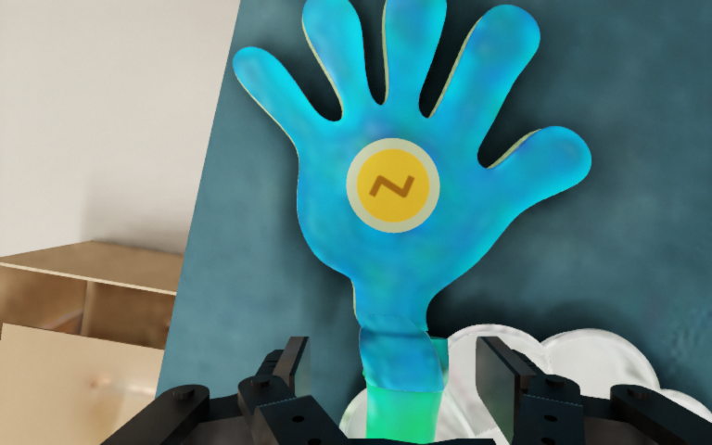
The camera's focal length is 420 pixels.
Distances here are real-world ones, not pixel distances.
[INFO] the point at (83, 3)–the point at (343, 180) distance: 0.939 m
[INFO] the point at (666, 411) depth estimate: 0.098 m
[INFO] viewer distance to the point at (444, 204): 0.154 m
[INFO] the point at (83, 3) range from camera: 0.820 m
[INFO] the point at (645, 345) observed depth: 0.179 m
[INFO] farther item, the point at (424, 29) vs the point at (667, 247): the point at (667, 247)
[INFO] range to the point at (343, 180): 0.155 m
